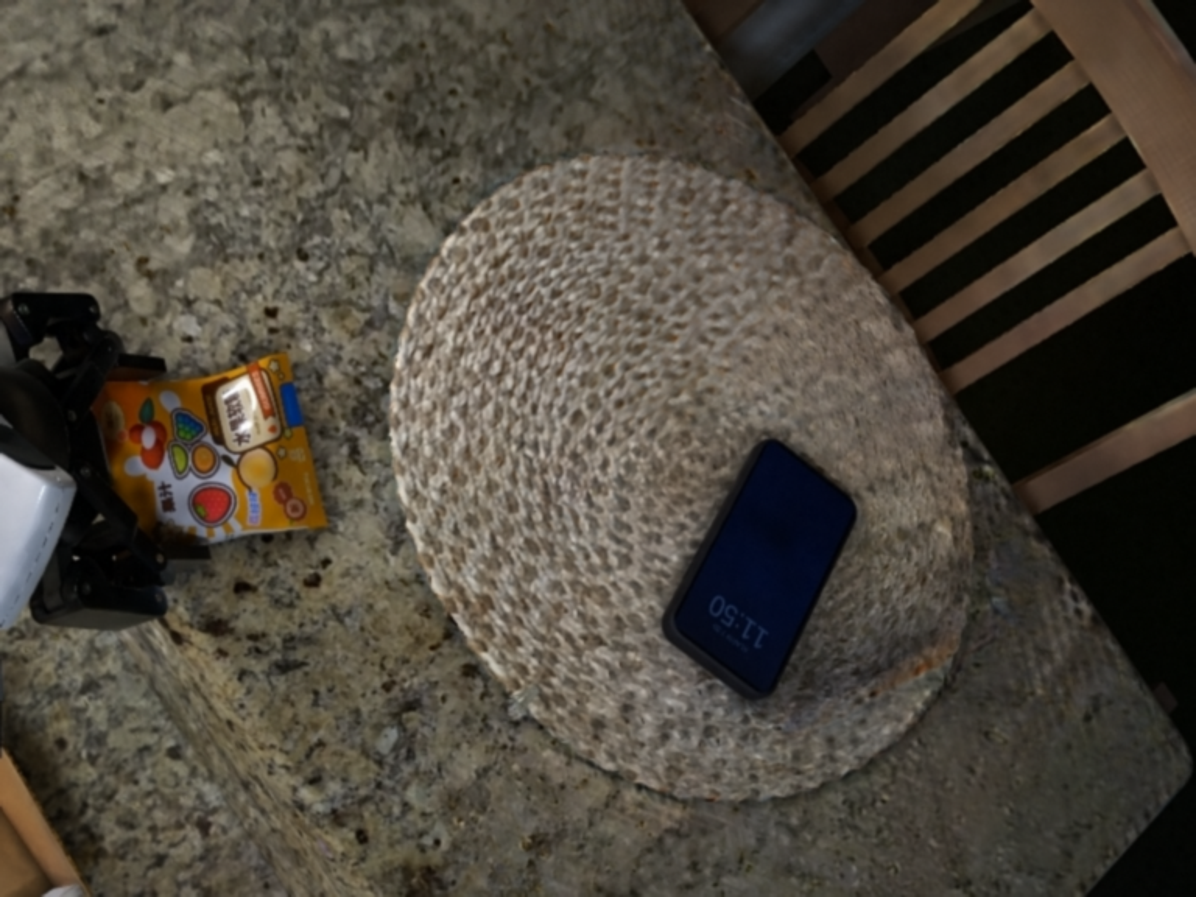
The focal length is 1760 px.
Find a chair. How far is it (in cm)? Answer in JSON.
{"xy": [1100, 31], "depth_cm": 119.1}
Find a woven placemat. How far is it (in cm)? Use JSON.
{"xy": [517, 458], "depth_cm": 93.5}
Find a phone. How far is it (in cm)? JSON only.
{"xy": [740, 605], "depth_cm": 95.4}
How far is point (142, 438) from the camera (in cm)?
83.1
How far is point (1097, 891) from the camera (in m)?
2.272
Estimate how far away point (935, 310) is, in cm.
137.1
